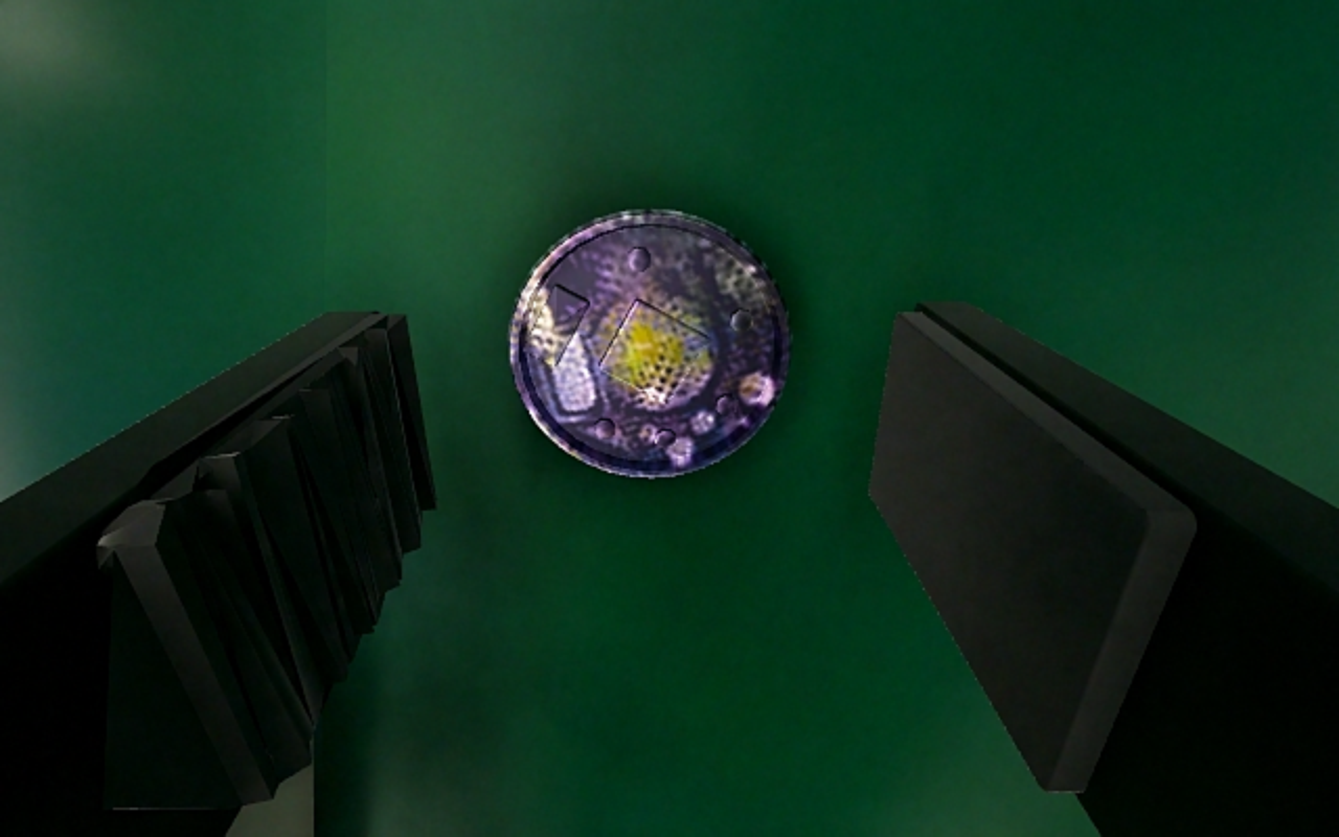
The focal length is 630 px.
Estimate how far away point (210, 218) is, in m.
0.09
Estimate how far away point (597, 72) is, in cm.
8.7
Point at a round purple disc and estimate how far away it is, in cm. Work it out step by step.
Position in the image: (670, 377)
Edges: (508, 343), (792, 343)
Size in pixels = 792 − 508 = 284 px
True size ≈ 4.3 cm
Distance = focal length × true size / size in pixels = 630 × 4.3 / 284 = 9.5 cm
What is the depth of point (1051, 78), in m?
0.09
